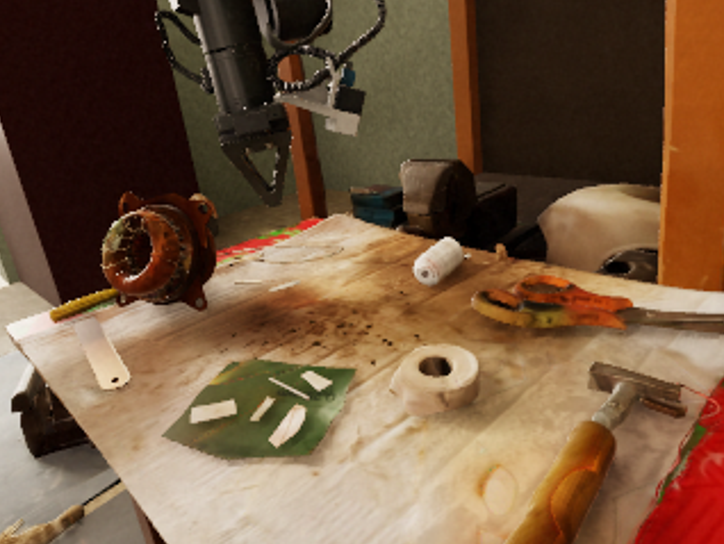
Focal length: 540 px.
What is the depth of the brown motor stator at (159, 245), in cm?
57.0
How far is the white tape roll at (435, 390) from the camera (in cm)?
37.2
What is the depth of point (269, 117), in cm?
49.1
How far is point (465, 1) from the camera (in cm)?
125.5
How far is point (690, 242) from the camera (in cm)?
55.6
